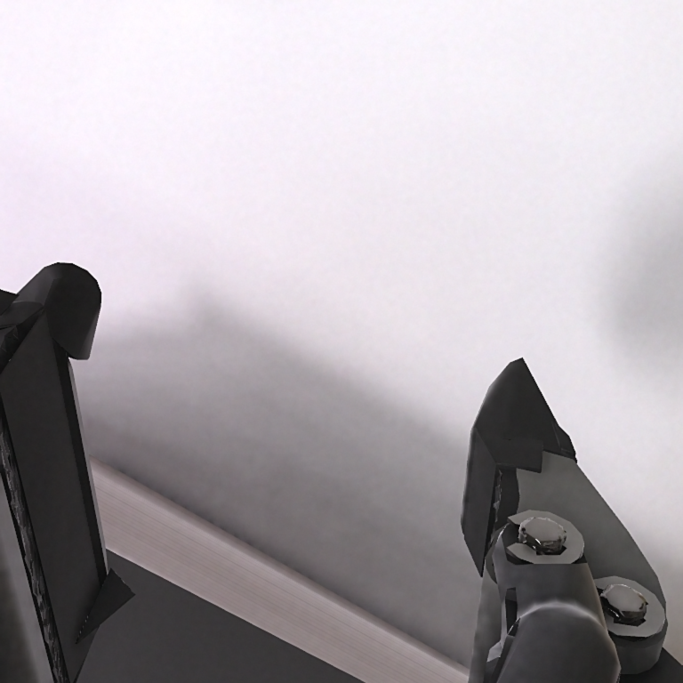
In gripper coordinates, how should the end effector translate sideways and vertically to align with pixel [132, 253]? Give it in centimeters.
left: 5.4 and down: 1.6

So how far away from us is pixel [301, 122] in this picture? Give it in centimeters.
23.4

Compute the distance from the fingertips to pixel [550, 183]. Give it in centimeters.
13.2

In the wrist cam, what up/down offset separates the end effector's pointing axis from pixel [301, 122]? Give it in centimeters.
up: 1.9

